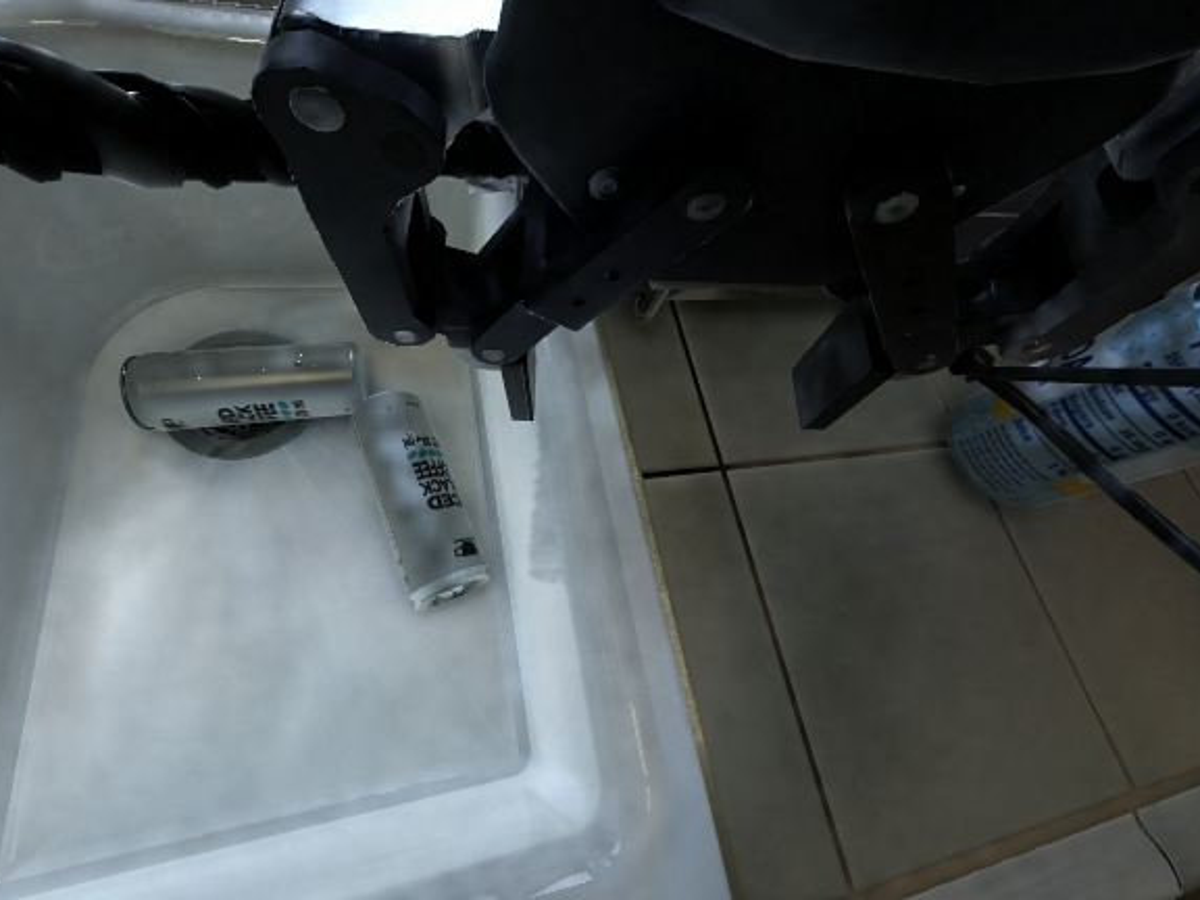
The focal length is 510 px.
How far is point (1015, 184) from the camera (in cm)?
7.2
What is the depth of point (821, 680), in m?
0.217
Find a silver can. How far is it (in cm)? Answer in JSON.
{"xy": [436, 573], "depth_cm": 33.5}
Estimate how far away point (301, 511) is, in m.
0.392
